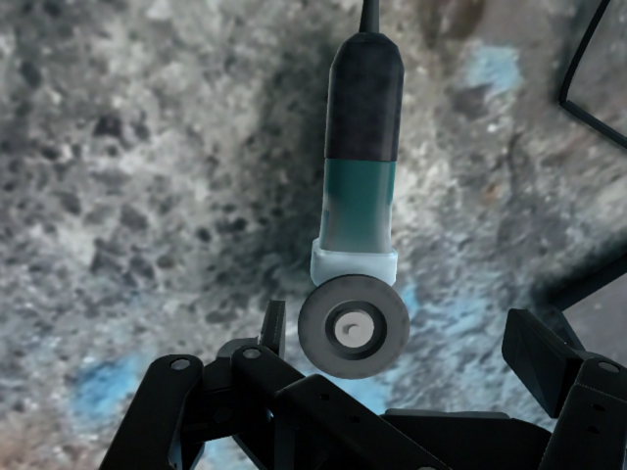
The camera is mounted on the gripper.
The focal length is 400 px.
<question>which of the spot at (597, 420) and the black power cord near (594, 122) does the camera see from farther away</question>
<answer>the black power cord near (594, 122)</answer>
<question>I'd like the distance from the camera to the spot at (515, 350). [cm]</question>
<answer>roughly 14.9 cm</answer>
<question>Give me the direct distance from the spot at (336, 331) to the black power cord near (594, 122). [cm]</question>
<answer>roughly 25.5 cm</answer>
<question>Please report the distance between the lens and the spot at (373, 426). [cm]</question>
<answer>roughly 8.0 cm</answer>
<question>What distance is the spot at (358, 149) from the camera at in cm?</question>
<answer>roughly 27.0 cm</answer>
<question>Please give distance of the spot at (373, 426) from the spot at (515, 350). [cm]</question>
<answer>roughly 9.4 cm</answer>
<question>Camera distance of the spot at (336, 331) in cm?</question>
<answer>roughly 29.0 cm</answer>
